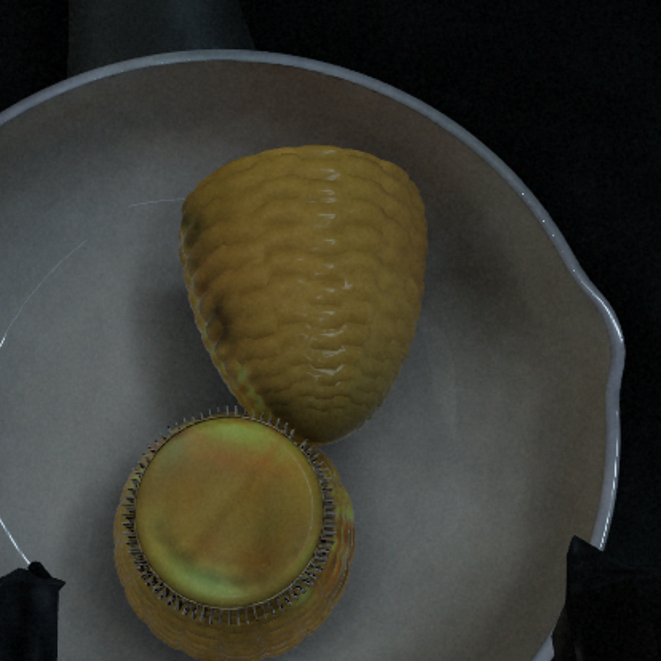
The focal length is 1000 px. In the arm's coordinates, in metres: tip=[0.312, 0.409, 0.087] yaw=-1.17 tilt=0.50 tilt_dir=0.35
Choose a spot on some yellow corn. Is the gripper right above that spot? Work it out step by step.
Yellow corn: pixel (269, 516)
Where the gripper would land: (285, 593)
Error right in the image ≈ -0.002 m
Error up in the image ≈ 0.010 m
Image right, in the arm's axes = (cos(yaw), sin(yaw)) = (cos(-1.17), sin(-1.17)) = (0.390, -0.921)
Image up, in the arm's axes = (-sin(yaw), cos(yaw)) = (0.921, 0.390)
Move = error right × image right + error up × image up = -0.002 × (0.390, -0.921) + 0.010 × (0.921, 0.390) = (0.008, 0.006) m
Goal = tip + move = (0.312, 0.409) + (0.008, 0.006) = (0.320, 0.415) m
Distance to move = √(0.008² + 0.006²) = 0.010 m
Lined up (within 0.02 m)? 0.010 < 0.02, so yes
